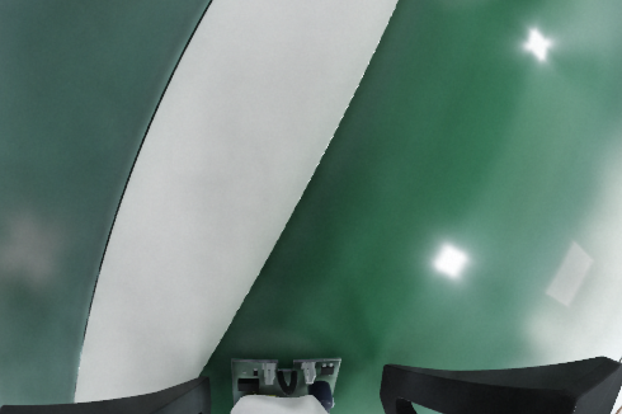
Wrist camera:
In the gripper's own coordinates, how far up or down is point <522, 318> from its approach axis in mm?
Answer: up 11mm
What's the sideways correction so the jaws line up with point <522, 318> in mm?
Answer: right 103mm
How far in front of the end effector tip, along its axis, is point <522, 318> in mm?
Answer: approx. 6mm
